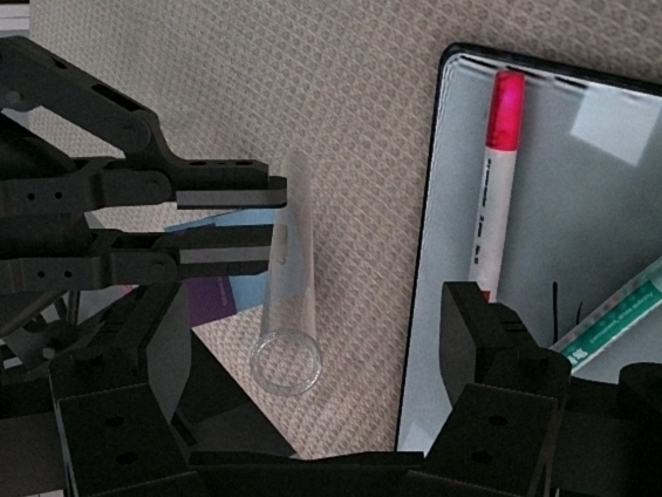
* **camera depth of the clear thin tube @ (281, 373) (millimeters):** 175
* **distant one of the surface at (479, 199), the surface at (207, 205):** surface at (479, 199)
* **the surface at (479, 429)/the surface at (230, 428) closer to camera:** surface at (479, 429)
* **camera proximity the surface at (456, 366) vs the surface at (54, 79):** surface at (456, 366)
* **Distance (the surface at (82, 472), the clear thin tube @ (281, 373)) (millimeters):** 91
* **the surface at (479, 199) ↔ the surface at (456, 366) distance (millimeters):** 264
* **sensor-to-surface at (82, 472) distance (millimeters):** 85
